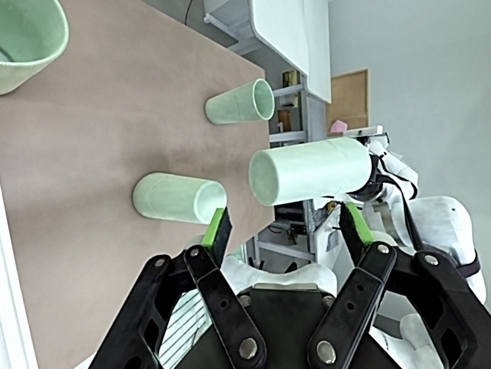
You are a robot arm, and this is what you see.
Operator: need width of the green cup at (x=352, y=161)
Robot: 7.2 cm
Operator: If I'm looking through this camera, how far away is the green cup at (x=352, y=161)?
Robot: 25.7 cm
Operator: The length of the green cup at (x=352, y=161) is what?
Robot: 17.3 cm
